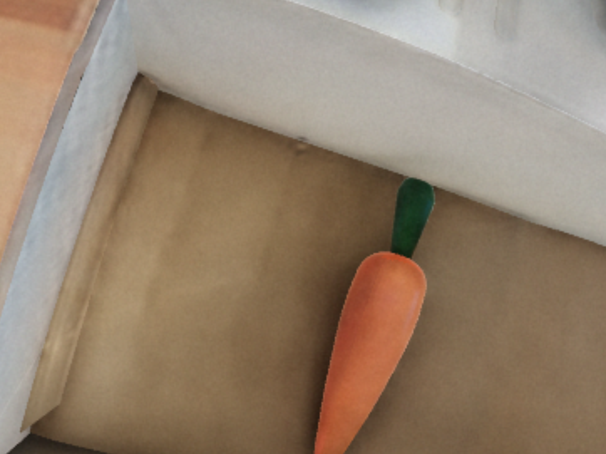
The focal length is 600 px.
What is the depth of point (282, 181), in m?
0.248
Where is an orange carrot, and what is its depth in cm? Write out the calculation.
Pixel: (389, 295)
Opposite edges: (341, 315), (409, 338)
Size in the image = sqrt((409 - 341)**2 + (338 - 315)**2) = 72 px
Actual size ~ 2.8 cm
Distance from the camera = focal length * actual size / size in the image = 600 * 2.8 / 72 = 23.3 cm
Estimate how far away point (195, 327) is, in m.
0.239
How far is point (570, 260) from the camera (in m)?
0.251
